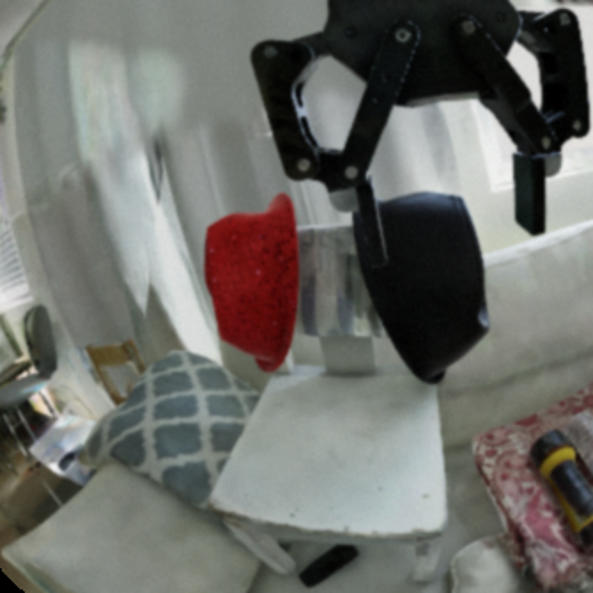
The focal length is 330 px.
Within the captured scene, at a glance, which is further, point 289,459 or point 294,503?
point 289,459

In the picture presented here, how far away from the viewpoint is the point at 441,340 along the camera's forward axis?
1.162 feet

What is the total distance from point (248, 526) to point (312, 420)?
0.572 feet

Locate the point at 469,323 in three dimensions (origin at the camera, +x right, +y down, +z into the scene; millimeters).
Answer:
(198, 36, 344)

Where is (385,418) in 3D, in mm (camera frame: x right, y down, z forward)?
(111, 166, 410)

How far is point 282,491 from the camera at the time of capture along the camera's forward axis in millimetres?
343

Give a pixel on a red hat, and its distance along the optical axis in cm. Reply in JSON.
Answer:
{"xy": [257, 298], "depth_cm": 41.7}

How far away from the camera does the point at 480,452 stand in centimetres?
46.0

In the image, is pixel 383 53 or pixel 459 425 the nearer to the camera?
pixel 383 53

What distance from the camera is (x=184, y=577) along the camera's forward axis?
359 mm

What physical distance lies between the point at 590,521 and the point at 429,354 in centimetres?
32.9

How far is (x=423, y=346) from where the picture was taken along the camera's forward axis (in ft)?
1.186

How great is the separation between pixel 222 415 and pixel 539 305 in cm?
64.3

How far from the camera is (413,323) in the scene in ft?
1.162

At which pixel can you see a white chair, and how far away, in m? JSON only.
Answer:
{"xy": [344, 450], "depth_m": 0.379}

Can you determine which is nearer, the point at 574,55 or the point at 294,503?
the point at 574,55

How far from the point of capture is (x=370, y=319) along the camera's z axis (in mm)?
407

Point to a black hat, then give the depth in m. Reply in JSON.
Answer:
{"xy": [429, 324], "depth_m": 0.349}

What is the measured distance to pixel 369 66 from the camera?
9.8 centimetres

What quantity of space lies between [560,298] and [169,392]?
0.793 metres
